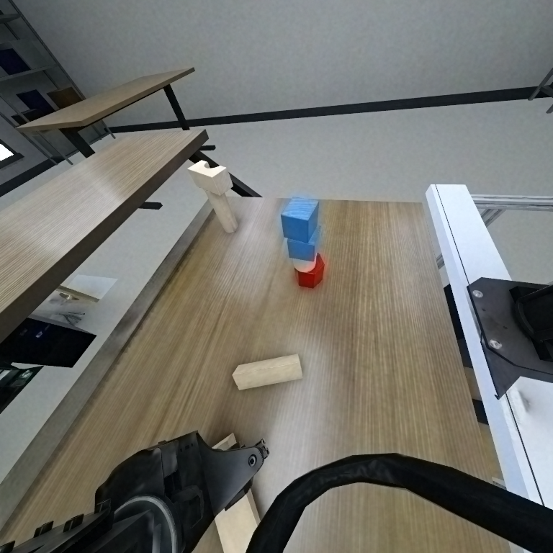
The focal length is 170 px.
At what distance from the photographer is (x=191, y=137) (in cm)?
30.0

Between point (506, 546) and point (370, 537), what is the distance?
9.5cm

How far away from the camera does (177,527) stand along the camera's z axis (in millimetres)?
76

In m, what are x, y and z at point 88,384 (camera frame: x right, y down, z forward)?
(-0.246, 0.142, 0.228)

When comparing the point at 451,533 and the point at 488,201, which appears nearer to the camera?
the point at 451,533

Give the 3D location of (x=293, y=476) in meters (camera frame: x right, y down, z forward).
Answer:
(0.016, 0.184, 0.160)

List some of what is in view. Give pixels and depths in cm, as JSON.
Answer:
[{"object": "red hexagonal block", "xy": [311, 281], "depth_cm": 24.2}, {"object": "wooden upright cylinder", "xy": [226, 214], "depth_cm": 31.8}, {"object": "blue block", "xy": [297, 217], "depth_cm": 15.6}]

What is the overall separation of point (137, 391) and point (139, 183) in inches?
10.51

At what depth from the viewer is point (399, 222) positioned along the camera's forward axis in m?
0.308

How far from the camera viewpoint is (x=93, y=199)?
0.222 metres

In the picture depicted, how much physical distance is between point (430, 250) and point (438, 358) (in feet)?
0.530

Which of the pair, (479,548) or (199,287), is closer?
(479,548)

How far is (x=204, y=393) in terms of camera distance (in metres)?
0.205

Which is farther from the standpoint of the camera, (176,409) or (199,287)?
(199,287)

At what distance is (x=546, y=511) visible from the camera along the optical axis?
0.025m

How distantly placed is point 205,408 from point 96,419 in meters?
0.134

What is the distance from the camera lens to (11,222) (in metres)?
0.219

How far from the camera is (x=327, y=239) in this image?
1.013ft
